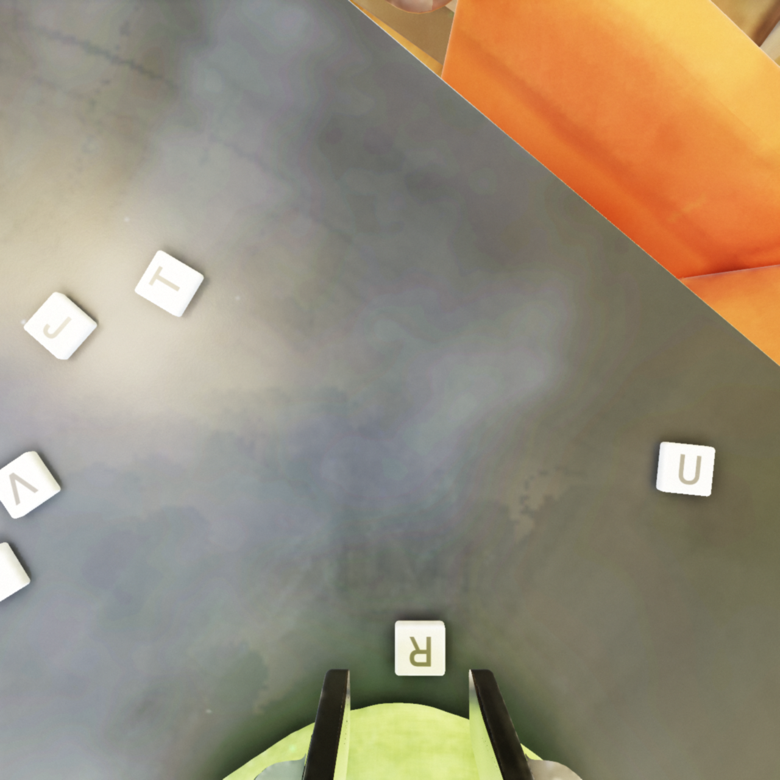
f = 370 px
Measured along the approach axis, the fingertips are short of the white tile seen at (x=415, y=643) by 2.4 cm.
The fingertips would come level with pixel (x=105, y=648) after a forward move of 2.9 cm.
Pixel (x=546, y=604) lies to the gripper's right.
